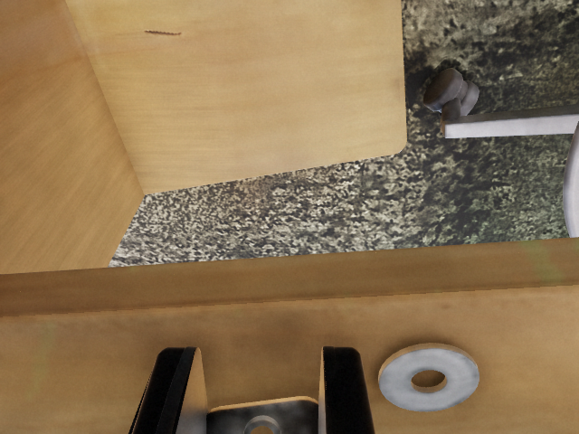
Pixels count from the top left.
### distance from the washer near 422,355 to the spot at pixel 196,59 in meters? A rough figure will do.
The direct distance between the washer near 422,355 and the spot at pixel 196,59 works out to 0.69 m.

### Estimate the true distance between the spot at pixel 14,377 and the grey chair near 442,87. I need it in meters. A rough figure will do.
As the crow flies, the spot at pixel 14,377 to the grey chair near 442,87 is 0.70 m.

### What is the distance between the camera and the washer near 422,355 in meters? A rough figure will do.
In this image, the depth of the washer near 422,355 is roughly 0.10 m.

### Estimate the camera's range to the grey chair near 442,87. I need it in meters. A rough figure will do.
The grey chair near 442,87 is at a depth of 0.71 m.

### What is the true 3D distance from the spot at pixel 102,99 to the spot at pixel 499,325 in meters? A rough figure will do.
The real-world distance between the spot at pixel 102,99 and the spot at pixel 499,325 is approximately 0.75 m.

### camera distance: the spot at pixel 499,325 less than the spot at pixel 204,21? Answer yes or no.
yes

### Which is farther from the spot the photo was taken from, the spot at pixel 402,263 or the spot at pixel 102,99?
Depth comparison of the spot at pixel 402,263 and the spot at pixel 102,99: the farther is the spot at pixel 102,99.

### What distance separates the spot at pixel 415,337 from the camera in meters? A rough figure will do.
In camera coordinates, the spot at pixel 415,337 has a depth of 0.10 m.

